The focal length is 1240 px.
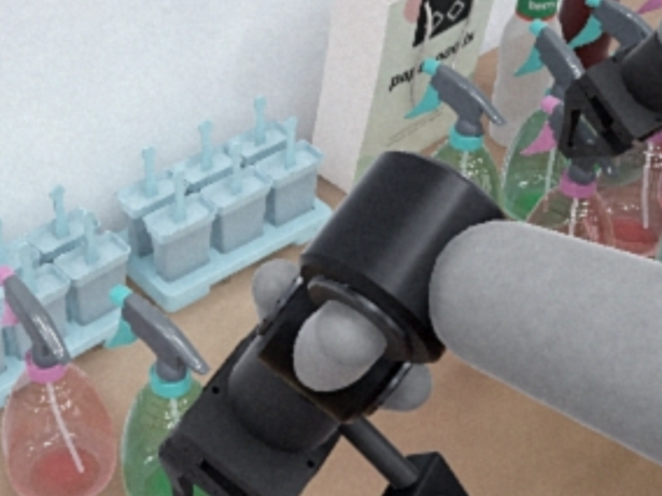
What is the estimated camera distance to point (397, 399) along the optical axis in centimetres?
50.5

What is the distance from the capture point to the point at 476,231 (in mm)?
433

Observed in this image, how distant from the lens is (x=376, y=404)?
0.498 meters

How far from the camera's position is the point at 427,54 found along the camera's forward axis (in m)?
1.198

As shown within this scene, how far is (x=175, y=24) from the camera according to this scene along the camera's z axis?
44.80 inches

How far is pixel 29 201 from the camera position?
1.121 meters

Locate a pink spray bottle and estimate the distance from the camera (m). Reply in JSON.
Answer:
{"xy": [43, 457], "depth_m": 0.915}

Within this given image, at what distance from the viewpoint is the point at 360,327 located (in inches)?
17.58
